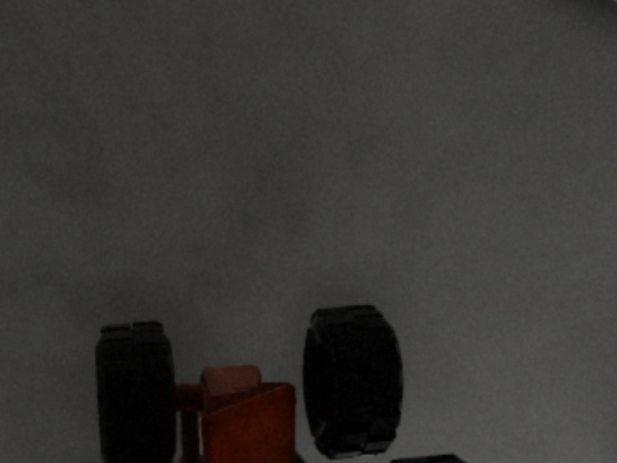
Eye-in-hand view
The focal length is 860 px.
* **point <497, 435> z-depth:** 0.242 m
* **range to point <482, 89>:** 0.171 m
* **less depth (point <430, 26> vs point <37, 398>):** Point <430, 26>
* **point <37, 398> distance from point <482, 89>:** 0.116 m
